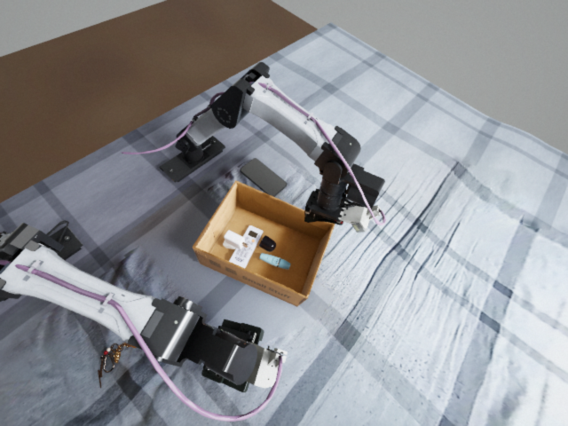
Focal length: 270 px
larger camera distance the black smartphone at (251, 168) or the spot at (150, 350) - the black smartphone at (251, 168)
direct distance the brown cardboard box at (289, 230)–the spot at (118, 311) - 52.0cm
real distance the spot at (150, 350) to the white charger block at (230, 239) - 36.3cm
